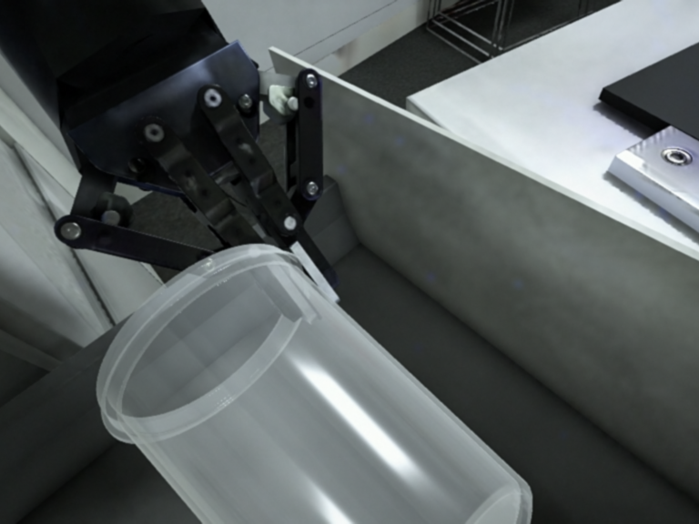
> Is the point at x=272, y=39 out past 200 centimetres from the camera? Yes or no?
No
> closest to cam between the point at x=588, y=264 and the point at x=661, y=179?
The point at x=588, y=264
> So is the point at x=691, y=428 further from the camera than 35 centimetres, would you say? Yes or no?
No
